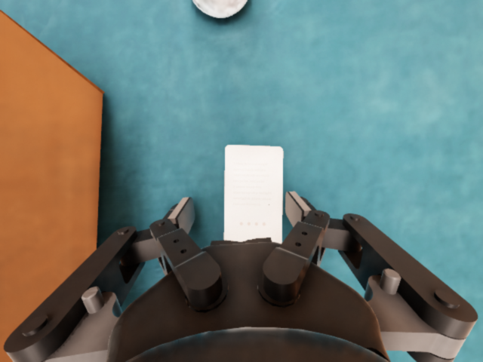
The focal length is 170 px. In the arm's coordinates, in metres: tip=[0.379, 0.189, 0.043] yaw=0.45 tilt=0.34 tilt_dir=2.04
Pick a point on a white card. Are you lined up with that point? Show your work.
White card: at (249, 191)
Where the gripper would land: (239, 200)
Gap right in the image ≈ 0.010 m
Gap up in the image ≈ 0.009 m
Image right, in the arm's axes = (cos(yaw), sin(yaw)) = (cos(0.45), sin(0.45)) = (0.900, 0.435)
Image up, in the arm's axes = (-sin(yaw), cos(yaw)) = (-0.435, 0.900)
Move = gap right * image right + gap up * image up = 0.010 * (0.900, 0.435) + 0.009 * (-0.435, 0.900) = (0.005, 0.012) m
Goal = tip + move = (0.379, 0.189) + (0.005, 0.012) = (0.384, 0.201) m
Length of the move = sqrt(0.005^2 + 0.012^2) = 0.013 m
Lined up (within 0.02 m)? 0.013 < 0.02, so yes
